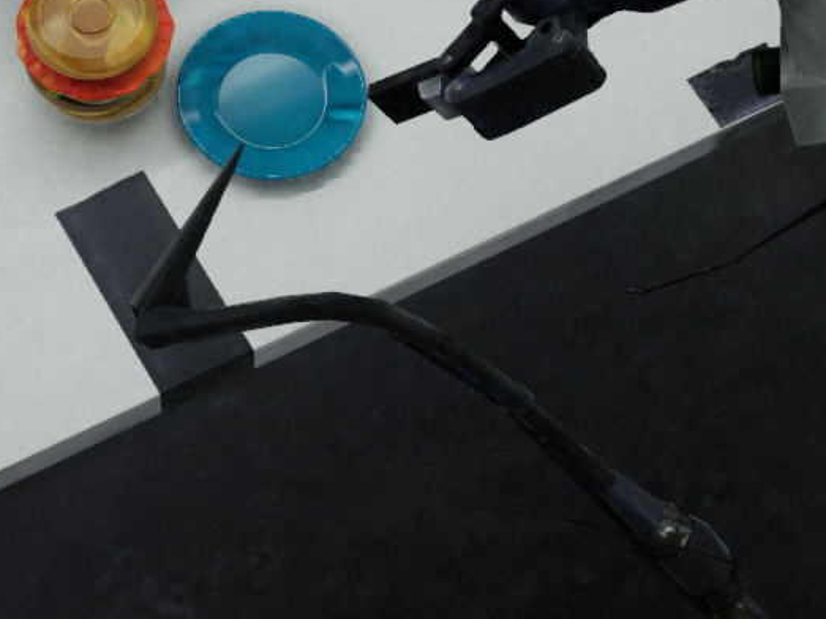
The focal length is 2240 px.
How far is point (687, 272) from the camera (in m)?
1.96
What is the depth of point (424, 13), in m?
1.19
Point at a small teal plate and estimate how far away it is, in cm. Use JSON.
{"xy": [251, 84], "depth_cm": 115.9}
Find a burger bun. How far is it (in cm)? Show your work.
Pixel: (82, 7)
Edges: (25, 20), (157, 20)
Span in the image = 157 - 25 = 132 px
Actual span ≈ 6.5 cm
Distance from the camera = focal length · actual span / span in the image = 2240 · 6.5 / 132 = 110.3 cm
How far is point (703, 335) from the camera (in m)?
1.93
